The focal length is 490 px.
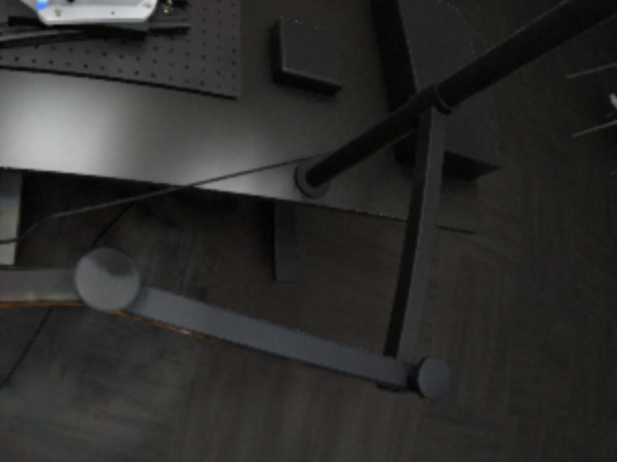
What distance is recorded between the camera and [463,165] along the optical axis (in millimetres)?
886

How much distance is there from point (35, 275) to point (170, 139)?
45.5 centimetres

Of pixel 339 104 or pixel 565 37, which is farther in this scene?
pixel 339 104

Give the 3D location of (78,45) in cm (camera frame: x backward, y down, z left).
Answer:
(-62.7, -27.8, 32.4)

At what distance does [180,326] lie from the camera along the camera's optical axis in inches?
12.07

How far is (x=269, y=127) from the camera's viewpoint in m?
0.76

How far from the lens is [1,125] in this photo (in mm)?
557

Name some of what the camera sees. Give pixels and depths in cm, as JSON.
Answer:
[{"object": "small black box", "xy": [316, 49], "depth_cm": 80.0}]

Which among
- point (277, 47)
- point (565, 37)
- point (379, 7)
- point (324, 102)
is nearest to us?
point (565, 37)

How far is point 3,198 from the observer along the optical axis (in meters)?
1.11

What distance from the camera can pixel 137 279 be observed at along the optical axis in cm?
25.5

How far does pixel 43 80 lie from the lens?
601 mm

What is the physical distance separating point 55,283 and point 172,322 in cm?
8.2

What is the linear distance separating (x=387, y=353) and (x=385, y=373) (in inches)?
1.92

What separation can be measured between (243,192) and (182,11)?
32.1 centimetres

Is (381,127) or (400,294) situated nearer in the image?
(400,294)

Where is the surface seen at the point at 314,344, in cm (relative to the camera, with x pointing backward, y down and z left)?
(-35.1, 8.2, -0.5)

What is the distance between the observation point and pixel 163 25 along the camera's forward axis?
0.68 meters
